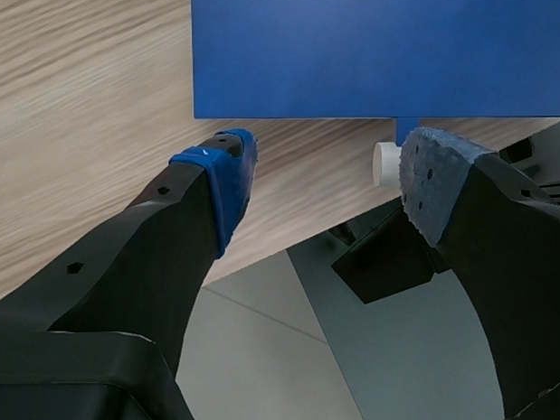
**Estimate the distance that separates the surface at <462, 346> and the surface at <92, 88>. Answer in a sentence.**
It's about 0.695 metres.

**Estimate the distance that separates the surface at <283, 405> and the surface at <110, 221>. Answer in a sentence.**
It's about 0.958 metres.

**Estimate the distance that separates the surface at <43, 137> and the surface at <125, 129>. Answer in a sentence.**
It's about 0.040 metres.

